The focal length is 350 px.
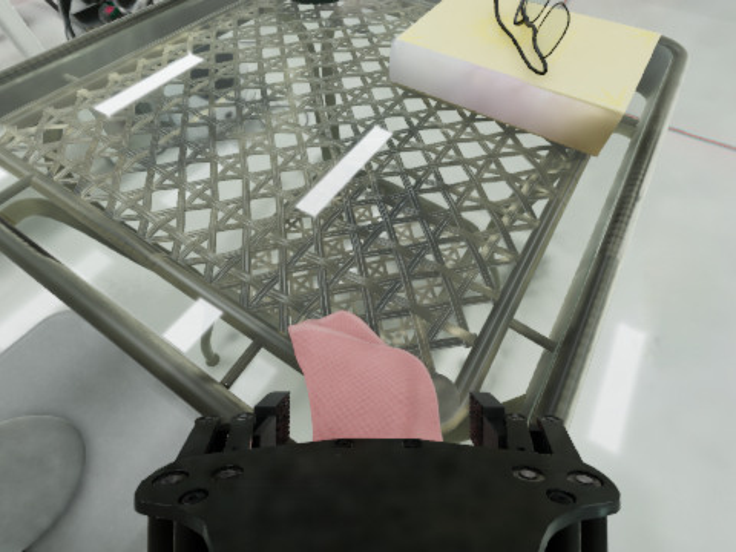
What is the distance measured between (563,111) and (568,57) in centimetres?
6.8

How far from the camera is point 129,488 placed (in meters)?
0.53

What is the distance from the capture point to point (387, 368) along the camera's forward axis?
0.17 m

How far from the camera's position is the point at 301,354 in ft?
0.59

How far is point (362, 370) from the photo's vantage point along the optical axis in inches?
6.85

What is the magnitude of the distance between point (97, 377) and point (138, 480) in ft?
0.64

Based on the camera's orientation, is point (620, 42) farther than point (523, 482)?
Yes

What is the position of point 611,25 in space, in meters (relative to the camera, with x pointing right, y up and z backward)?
(0.255, 0.260, -0.359)

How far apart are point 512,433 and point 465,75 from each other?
0.34m

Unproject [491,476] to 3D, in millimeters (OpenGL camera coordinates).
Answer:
(25, -39, -68)

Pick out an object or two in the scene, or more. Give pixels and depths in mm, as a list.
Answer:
- pale yellow book (474, 75): 331 mm
- black framed eyeglasses (552, 37): 312 mm

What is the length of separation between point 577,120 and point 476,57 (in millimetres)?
112

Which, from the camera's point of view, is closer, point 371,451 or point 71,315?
point 371,451

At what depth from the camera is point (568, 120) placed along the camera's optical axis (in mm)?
309

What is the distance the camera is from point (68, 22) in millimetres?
1248

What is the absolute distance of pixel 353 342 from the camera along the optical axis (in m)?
0.19

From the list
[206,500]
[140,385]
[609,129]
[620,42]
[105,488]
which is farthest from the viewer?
[140,385]

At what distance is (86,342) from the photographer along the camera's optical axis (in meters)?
0.65
